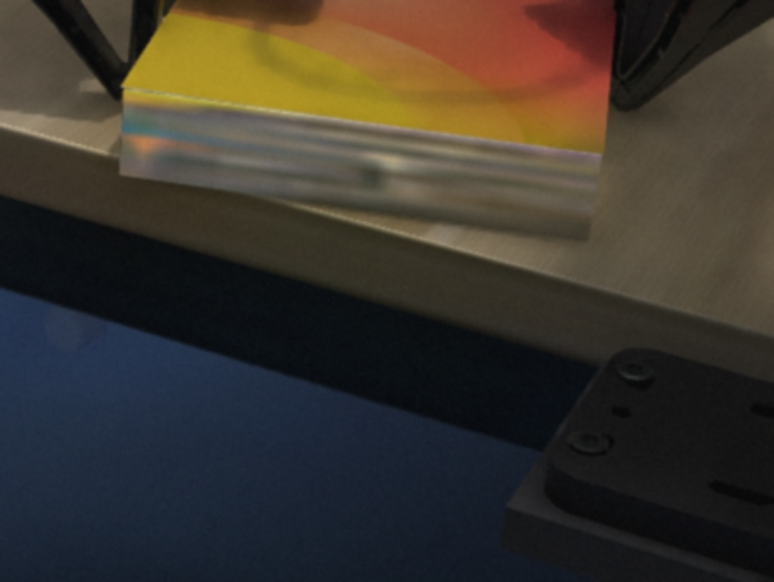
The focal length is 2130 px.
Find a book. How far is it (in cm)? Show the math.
Position in the image: (354, 102)
Endpoints: (162, 21), (609, 85)
Size in the image = sqrt((609 - 162)**2 + (85 - 21)**2) = 452 px
Real size ~ 15.0 cm
Distance from the camera = focal length * real size / size in the image = 2130 * 15.0 / 452 = 70.7 cm
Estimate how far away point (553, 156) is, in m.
0.644
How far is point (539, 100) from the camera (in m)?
0.674
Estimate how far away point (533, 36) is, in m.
0.724
